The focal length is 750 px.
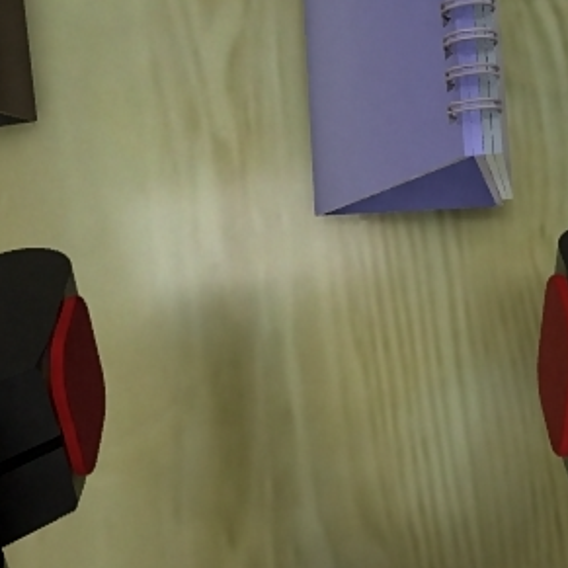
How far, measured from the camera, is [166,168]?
348 millimetres

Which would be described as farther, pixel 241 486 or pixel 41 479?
pixel 241 486

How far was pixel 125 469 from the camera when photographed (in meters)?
0.351

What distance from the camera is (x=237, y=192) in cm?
34.6

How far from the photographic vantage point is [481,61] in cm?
17.9

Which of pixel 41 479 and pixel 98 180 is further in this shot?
pixel 98 180

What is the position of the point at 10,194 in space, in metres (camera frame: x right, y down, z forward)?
(-0.127, -0.042, 0.353)

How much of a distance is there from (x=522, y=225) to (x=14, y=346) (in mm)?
251

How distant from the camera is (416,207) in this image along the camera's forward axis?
1.111ft

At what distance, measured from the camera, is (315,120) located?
332mm

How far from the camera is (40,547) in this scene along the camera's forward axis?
354 mm

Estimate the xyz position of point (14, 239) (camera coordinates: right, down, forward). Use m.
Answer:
(-0.124, -0.021, 0.353)

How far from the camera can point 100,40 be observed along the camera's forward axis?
1.147 ft

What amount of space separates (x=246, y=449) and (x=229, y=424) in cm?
1.4

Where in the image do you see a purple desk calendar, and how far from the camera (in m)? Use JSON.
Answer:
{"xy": [375, 94], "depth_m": 0.245}

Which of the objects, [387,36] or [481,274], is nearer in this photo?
[387,36]

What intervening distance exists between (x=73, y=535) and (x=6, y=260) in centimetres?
21.5

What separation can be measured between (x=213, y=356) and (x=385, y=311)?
0.081m
